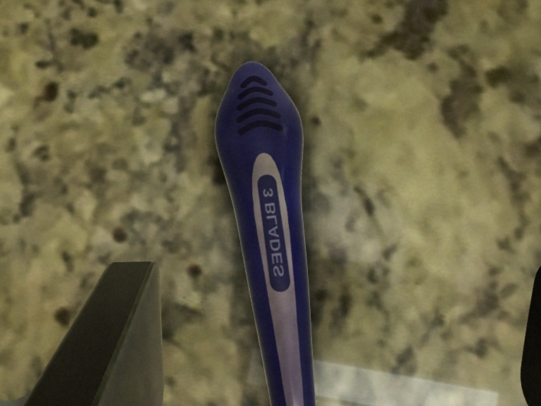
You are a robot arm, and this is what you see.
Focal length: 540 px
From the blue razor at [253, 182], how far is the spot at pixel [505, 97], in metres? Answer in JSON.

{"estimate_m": 0.071}

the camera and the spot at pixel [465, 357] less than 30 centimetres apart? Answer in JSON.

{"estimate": true}

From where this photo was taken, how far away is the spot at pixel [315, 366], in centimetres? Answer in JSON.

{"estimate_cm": 13.1}

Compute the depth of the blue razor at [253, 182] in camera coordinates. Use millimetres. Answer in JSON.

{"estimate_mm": 118}

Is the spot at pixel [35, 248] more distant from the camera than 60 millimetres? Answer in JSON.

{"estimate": true}

